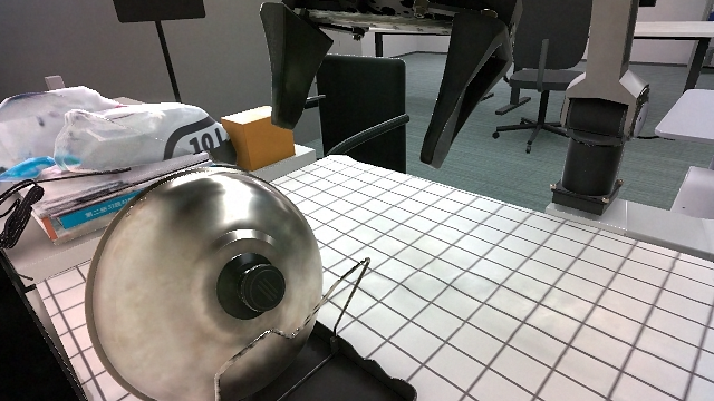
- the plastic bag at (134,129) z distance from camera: 69.4 cm
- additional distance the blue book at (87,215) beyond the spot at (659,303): 19.1 cm
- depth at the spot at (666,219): 65.3 cm
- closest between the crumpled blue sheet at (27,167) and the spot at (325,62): the crumpled blue sheet at (27,167)
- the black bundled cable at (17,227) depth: 61.4 cm
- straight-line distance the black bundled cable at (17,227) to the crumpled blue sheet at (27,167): 14.3 cm
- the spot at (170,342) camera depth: 29.7 cm
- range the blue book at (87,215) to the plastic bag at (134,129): 16.2 cm
